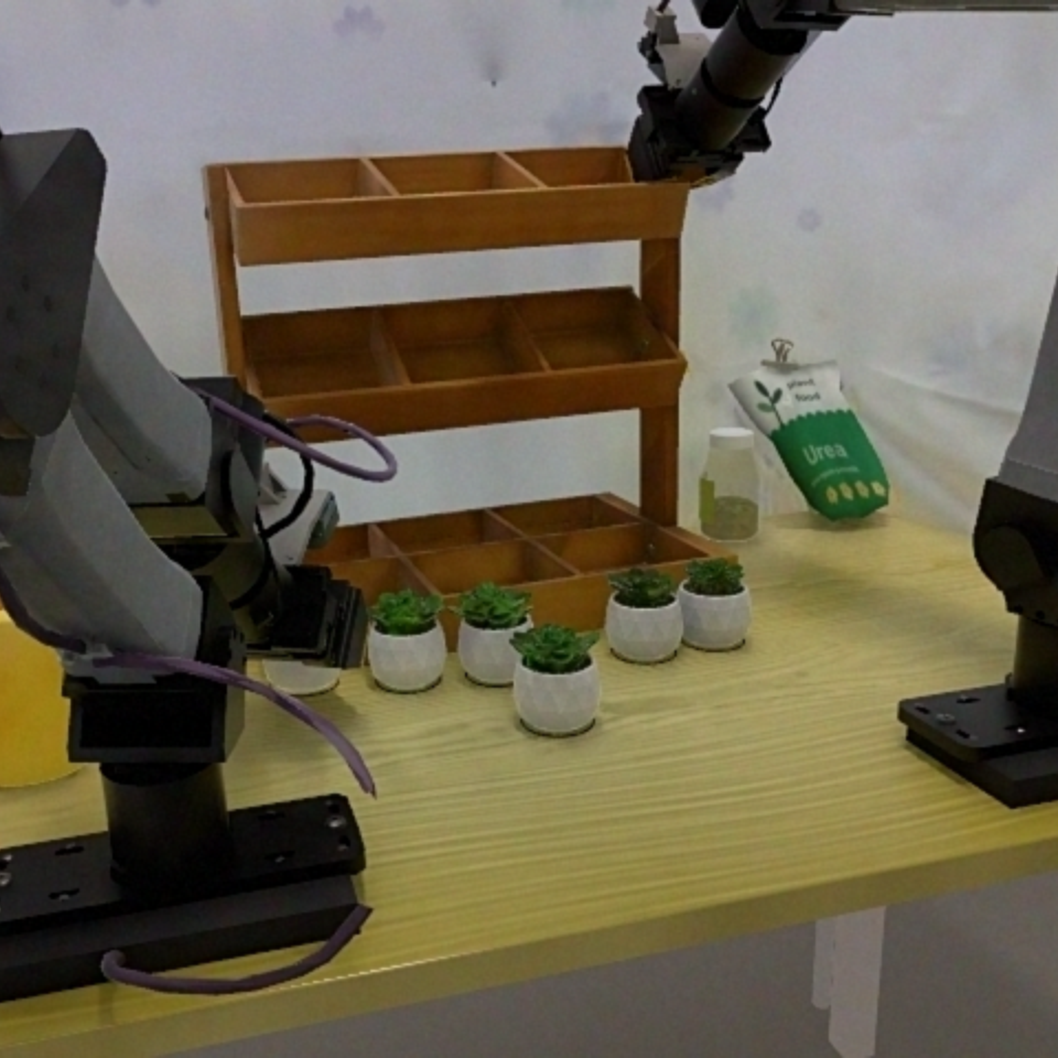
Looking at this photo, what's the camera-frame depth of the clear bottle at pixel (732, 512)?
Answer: 110.9 centimetres
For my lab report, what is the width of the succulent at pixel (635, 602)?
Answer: 5.8 centimetres
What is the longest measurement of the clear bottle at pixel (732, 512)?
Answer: 9.7 centimetres
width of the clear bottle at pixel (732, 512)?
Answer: 6.2 centimetres
